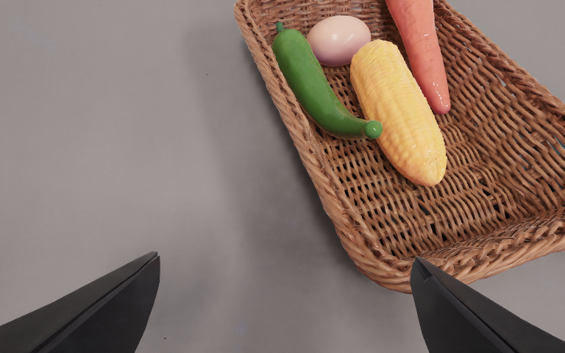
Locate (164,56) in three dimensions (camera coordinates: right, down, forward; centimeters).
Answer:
(-11.5, -11.6, 38.2)

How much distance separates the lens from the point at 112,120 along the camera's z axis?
325 millimetres

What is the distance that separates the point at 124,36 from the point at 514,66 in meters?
0.357

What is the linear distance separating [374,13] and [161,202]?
0.895 feet

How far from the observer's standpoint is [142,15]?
425mm

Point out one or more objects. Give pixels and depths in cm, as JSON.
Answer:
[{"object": "corn", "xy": [391, 77], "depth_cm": 28.5}, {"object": "green vegetable", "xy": [295, 64], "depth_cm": 32.1}]

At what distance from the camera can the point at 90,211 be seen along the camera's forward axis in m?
0.270

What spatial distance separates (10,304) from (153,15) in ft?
1.041

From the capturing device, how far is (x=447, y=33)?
0.349 meters

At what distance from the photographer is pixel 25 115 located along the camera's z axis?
0.322 m

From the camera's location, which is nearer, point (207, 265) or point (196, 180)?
point (207, 265)

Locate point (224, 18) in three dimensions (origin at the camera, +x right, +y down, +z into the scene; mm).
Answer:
(-64, -173, 431)

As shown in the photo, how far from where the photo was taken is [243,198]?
11.24 inches

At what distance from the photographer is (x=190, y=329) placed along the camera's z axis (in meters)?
0.226

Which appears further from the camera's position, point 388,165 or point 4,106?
point 4,106

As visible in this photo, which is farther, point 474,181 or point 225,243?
point 474,181

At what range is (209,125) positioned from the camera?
32.9cm

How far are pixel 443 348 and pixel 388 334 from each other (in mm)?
146
